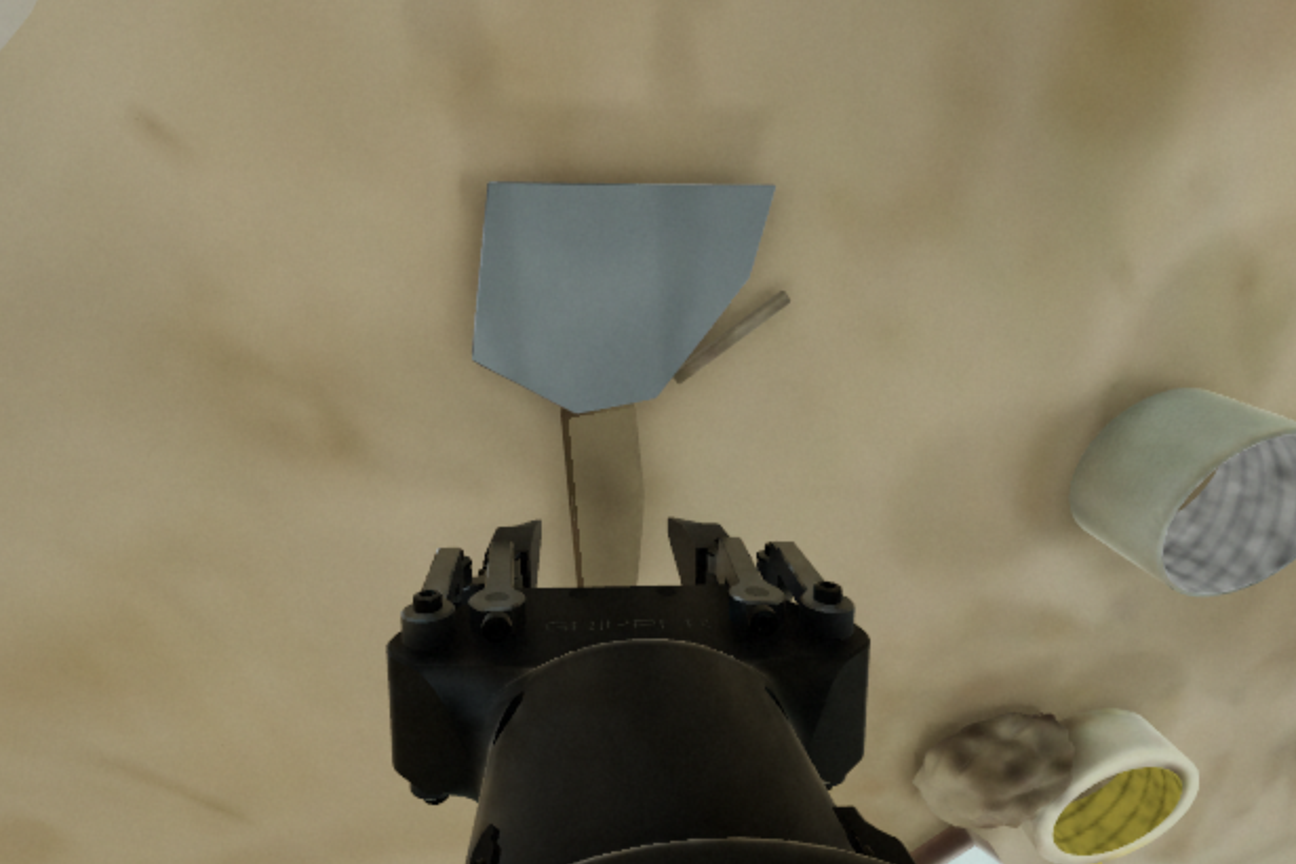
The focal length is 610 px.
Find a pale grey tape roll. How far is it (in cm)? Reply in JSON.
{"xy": [1208, 540], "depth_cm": 28.6}
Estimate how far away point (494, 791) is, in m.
0.075
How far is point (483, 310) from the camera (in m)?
0.206
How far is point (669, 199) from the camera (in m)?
0.199
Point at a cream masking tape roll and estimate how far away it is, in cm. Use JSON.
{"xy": [1164, 789], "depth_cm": 36.4}
